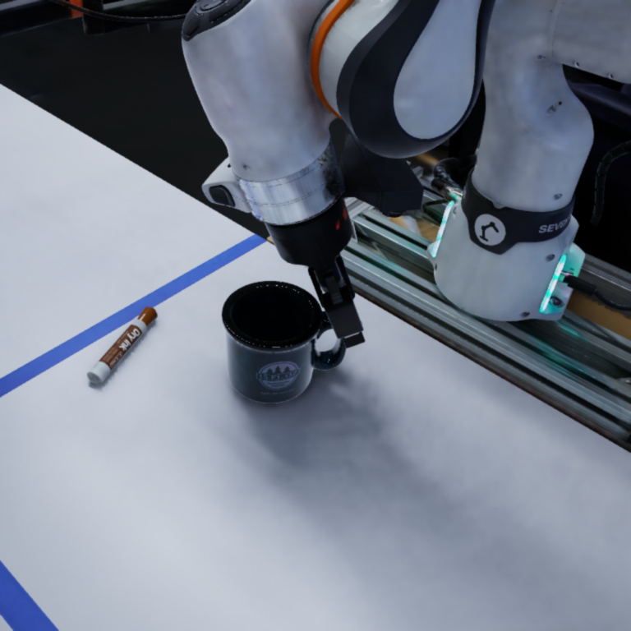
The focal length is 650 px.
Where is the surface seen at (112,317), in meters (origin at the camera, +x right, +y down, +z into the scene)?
(-0.244, 0.002, 0.785)

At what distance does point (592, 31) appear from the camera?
550 millimetres

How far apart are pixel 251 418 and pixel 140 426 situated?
0.370ft

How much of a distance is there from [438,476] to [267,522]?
0.581 feet

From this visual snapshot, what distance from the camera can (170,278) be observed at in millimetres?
846

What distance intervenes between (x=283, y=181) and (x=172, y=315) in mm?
329

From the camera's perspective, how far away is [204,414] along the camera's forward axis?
0.689 meters

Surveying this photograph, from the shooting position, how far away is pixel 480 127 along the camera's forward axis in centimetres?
106.0

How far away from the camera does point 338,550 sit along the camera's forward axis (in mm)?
587

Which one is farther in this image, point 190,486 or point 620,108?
point 620,108

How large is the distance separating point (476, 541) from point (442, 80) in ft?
1.341

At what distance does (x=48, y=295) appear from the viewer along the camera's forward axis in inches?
31.72

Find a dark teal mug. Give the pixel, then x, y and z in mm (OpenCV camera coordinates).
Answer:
[283,359], at (-33, 44, 657)

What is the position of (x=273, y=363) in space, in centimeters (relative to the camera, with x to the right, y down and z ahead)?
(-4.3, 4.8, 65.9)

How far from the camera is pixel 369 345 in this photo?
0.784 metres

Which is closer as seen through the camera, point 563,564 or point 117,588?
point 117,588

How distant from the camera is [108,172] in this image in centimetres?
102.3

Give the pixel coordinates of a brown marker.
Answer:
[100, 365]

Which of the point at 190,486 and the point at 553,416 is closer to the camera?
the point at 190,486
